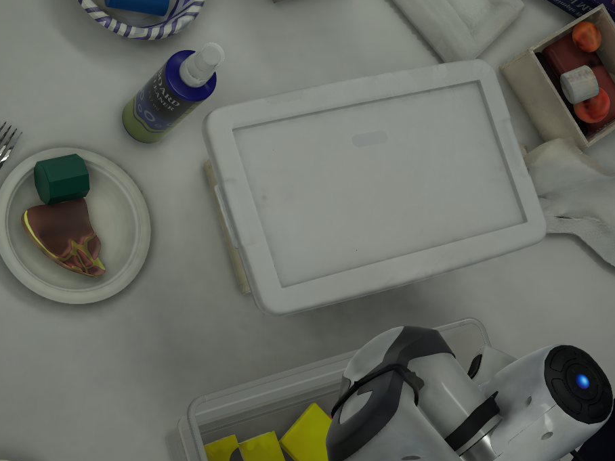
The white lid at (x=360, y=230) appears at a camera distance of 4 ft.
Measured from the camera, the spot at pixel (x=314, y=412) is 4 ft away.
The photo places the spot at pixel (x=588, y=361) at a depth of 4 ft.
The camera is separated from the green block at (x=52, y=182) by 4 ft.
The spot at pixel (x=267, y=73) appears at a camera distance of 5 ft.
Comparing the spot at pixel (x=607, y=311) and the spot at pixel (x=442, y=398), the more distant object is the spot at pixel (x=607, y=311).
The range from the camera to the spot at pixel (x=595, y=239) is 5 ft.
